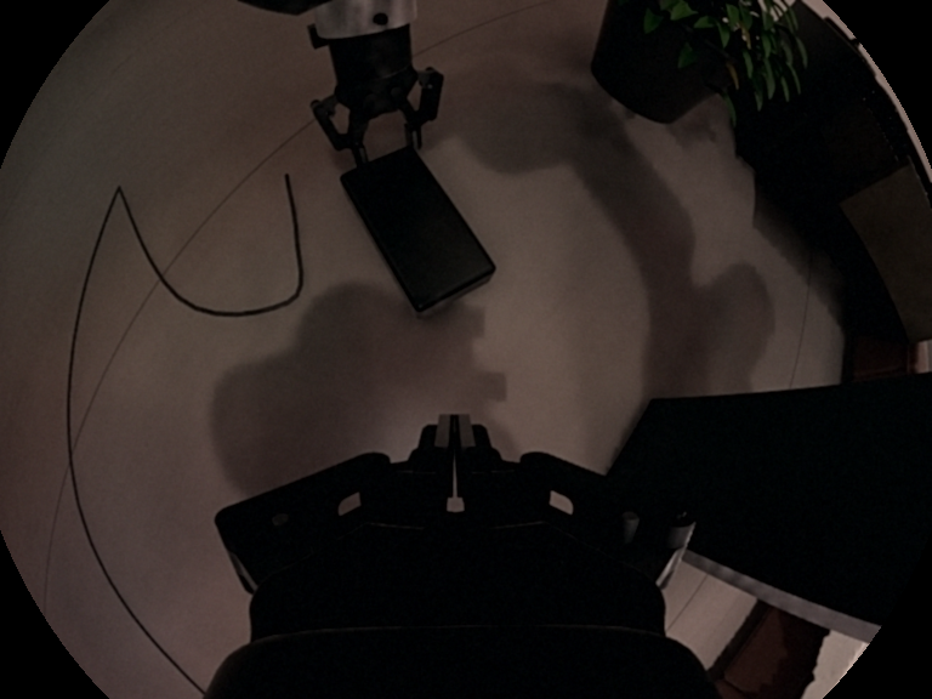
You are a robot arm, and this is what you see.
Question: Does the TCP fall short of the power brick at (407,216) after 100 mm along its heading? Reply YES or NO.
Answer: YES

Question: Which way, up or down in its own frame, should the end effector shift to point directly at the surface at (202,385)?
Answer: down

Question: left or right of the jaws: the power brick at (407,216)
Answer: left

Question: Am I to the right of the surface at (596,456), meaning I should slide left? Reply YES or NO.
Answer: NO

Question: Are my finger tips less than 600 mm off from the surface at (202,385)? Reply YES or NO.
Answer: YES

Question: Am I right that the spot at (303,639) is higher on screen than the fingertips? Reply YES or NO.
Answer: NO

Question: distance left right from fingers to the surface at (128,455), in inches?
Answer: 16.5 in left

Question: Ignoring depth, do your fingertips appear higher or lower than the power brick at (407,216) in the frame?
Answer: lower

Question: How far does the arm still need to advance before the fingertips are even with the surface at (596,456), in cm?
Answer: 17.8 cm

